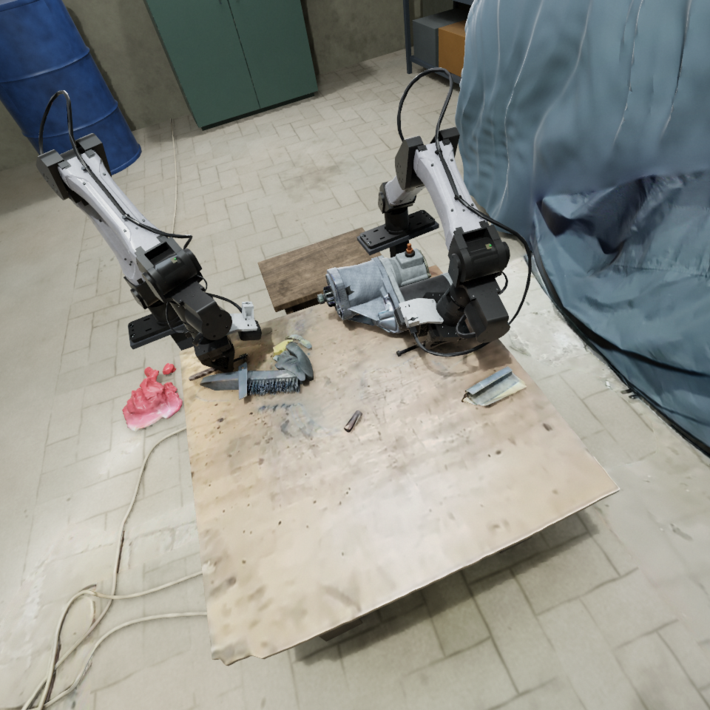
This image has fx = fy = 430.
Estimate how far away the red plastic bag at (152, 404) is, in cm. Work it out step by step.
Real size ≈ 19.7 cm
Endpoints: (137, 431), (166, 382)
Apparent size = sqrt((166 - 137)^2 + (431 - 382)^2) = 57 px
Distance = focal length * real size / apparent size = 430 * 19.7 / 57 = 148.6 cm
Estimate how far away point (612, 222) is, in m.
1.298
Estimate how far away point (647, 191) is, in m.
1.117
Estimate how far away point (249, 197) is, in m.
2.364
